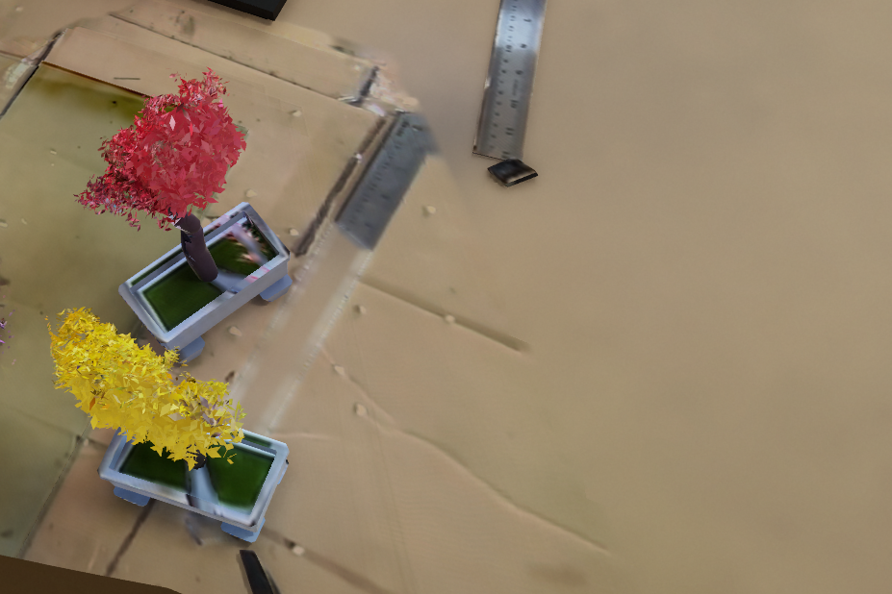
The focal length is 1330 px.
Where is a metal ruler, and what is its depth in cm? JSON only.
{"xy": [525, 4], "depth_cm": 102.7}
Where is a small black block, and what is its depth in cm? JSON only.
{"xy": [522, 172], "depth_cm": 94.8}
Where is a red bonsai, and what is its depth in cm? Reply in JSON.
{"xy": [203, 262], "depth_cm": 85.8}
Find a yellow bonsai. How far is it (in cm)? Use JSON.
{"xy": [143, 457], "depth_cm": 81.9}
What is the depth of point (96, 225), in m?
0.94
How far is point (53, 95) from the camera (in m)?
1.00
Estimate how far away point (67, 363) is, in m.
0.68
